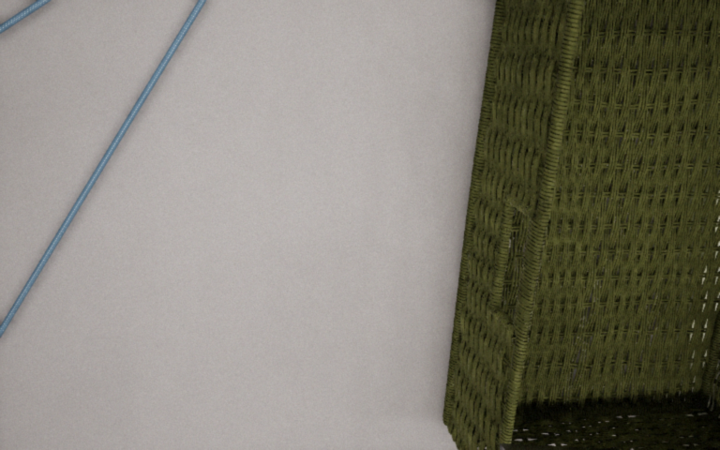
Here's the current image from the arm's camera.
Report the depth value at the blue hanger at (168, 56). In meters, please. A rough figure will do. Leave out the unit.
0.50
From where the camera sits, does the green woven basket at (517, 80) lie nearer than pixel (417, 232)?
yes
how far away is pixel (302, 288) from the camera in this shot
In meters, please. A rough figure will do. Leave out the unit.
0.58
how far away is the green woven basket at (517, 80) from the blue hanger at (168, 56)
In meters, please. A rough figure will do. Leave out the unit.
0.24
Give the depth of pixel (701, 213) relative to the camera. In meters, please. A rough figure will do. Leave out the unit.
0.63
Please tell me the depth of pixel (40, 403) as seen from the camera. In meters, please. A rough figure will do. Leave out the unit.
0.57
